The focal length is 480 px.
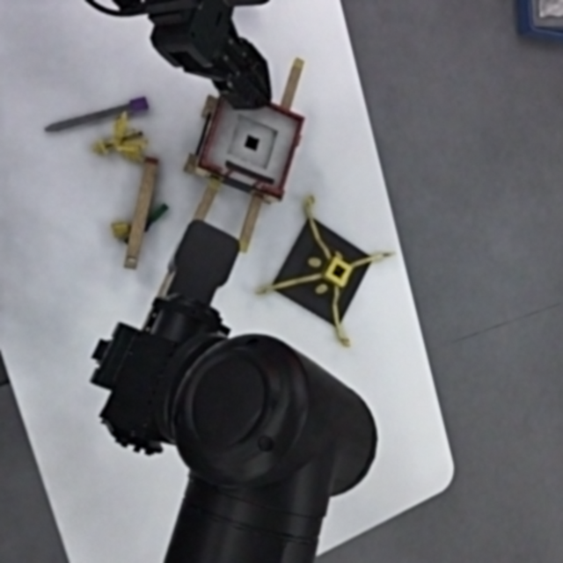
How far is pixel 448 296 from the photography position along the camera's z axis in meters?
1.792

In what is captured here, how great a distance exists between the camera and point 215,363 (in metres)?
0.238

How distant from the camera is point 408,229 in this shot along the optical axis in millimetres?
1737

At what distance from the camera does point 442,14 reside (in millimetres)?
1801

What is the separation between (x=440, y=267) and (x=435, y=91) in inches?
26.03

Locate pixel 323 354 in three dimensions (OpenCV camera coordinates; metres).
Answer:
(0.065, 0.114, 0.744)

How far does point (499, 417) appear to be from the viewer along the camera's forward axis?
6.126 feet

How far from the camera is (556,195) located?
1.987 m

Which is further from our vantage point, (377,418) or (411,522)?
(411,522)

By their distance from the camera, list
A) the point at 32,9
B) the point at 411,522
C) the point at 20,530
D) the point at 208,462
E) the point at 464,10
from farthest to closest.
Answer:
the point at 464,10
the point at 411,522
the point at 20,530
the point at 32,9
the point at 208,462

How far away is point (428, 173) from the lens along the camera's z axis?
1770 millimetres

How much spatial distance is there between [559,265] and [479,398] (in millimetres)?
668

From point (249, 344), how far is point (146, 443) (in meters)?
0.111

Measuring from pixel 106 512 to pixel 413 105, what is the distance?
5.364ft

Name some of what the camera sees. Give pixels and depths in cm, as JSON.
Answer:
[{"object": "plinth", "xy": [247, 161], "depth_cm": 62.5}, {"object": "roof", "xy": [325, 256], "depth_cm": 70.8}, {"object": "toy", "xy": [142, 106], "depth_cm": 64.5}, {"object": "pillar", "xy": [146, 194], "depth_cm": 63.4}, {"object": "phoenix", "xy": [120, 126], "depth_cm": 61.4}]

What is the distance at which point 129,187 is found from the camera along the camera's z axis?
65.0 centimetres

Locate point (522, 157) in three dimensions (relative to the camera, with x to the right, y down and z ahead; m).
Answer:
(0.975, -0.499, 1.927)

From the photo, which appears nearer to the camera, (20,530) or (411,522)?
(20,530)
